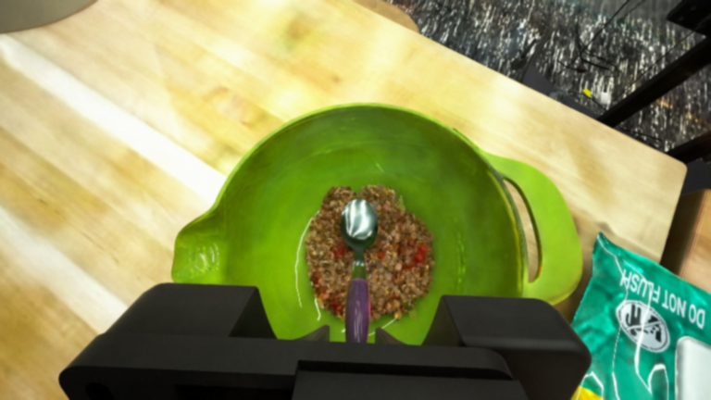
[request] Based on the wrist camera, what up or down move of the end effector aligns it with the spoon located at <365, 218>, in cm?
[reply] 0.7 up
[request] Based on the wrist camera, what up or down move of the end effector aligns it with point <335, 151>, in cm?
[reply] 6.4 up
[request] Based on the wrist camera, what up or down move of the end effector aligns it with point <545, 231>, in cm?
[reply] 3.7 up
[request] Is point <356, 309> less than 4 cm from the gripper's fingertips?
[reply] Yep
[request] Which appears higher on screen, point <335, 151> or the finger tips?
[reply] Point <335, 151>
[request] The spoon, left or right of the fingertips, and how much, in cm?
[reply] 0.7 right
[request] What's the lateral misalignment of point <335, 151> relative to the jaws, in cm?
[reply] 1.8 left
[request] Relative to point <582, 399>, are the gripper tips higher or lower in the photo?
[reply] Higher
